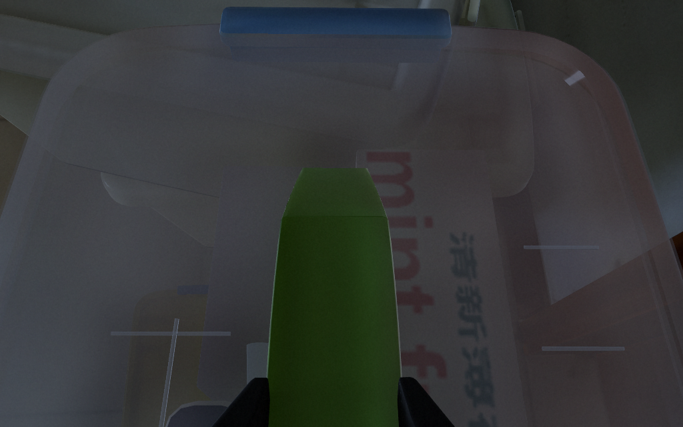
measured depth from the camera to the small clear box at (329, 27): 7.6 inches
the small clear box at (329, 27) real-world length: 3.2 inches
